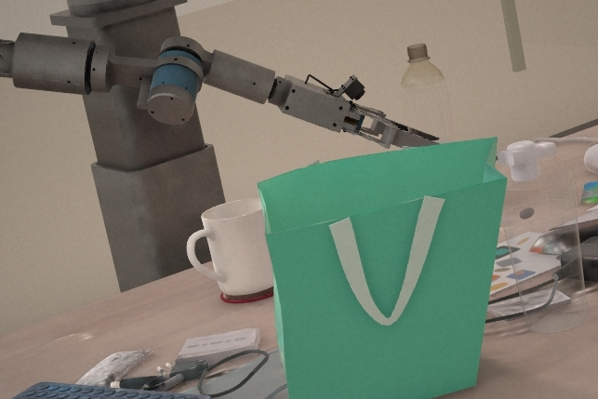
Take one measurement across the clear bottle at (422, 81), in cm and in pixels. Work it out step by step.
Real span ≈ 12.8 cm
Edge pixels: (416, 44), (432, 141)
Span in pixels = √((432 − 416)² + (141 − 44)²) = 98 px
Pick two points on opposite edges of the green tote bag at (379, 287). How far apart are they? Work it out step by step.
Real span ≈ 22.7 cm
Edge pixels: (274, 304), (493, 269)
Span in pixels = √((493 − 274)² + (304 − 269)²) = 222 px
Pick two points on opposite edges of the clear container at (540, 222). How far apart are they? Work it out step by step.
Real span ≈ 20.8 cm
Edge pixels: (534, 143), (549, 333)
Span in pixels = √((549 − 534)² + (333 − 143)²) = 191 px
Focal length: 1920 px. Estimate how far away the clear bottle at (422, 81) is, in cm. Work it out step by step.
Distance from the camera = focal length × real span / span in pixels = 1920 × 12.8 / 98 = 250.8 cm
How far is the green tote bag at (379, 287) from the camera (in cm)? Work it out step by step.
Distance from the camera = focal length × real span / span in pixels = 1920 × 22.7 / 222 = 196.3 cm
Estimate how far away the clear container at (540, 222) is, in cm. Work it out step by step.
Distance from the camera = focal length × real span / span in pixels = 1920 × 20.8 / 191 = 209.1 cm
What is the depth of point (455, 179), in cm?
198.5
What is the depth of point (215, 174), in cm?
271.6
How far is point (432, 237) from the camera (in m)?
1.856
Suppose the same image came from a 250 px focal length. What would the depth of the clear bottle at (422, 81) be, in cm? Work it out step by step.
Distance from the camera = focal length × real span / span in pixels = 250 × 12.8 / 98 = 32.7 cm
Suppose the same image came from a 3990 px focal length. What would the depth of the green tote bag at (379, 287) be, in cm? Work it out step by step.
Distance from the camera = focal length × real span / span in pixels = 3990 × 22.7 / 222 = 408.0 cm
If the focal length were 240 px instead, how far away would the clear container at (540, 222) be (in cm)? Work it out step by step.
Distance from the camera = focal length × real span / span in pixels = 240 × 20.8 / 191 = 26.1 cm
